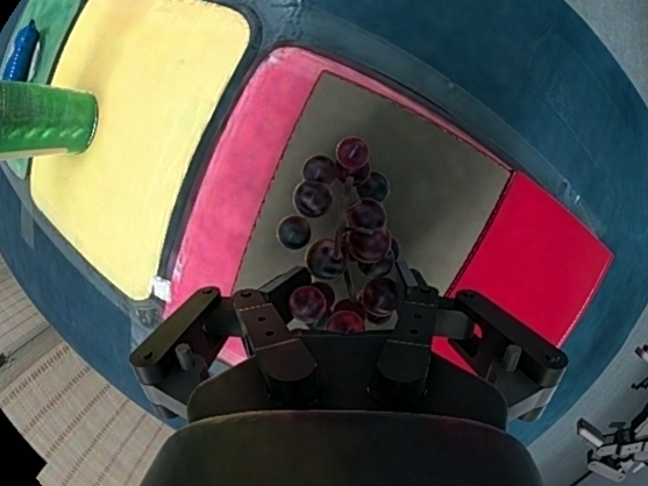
how far do my fingers have to go to hit the mat at pixel (147, 48), each way
Give it in inches. Count right and down and forward as positive. -> (-7, -7, +2)
Looking through the gripper camera, what's the vertical distance between the gripper's aim line and the green chip can at pixel (73, 128), in inches? Use signs: + is down. -> -5
For alignment with the green chip can at pixel (73, 128), is a rightward move of the end effector required? -> No.
